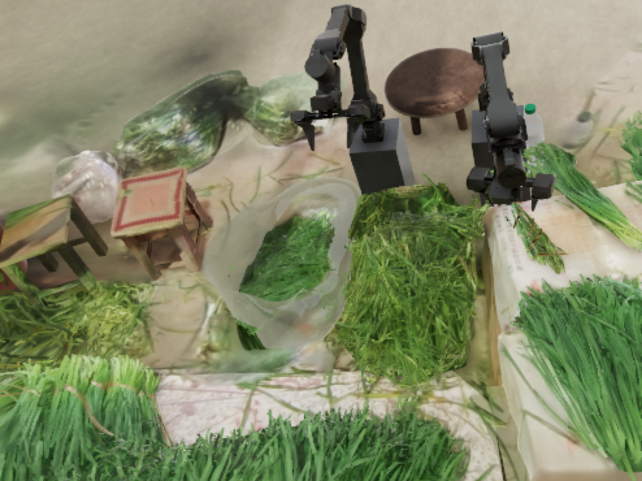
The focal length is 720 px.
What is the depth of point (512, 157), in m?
1.514
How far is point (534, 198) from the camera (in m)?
1.614
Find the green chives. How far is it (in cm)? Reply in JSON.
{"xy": [300, 298], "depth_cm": 201.6}
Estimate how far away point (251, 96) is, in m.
2.773
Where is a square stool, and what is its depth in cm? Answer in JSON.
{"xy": [181, 239], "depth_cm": 229.6}
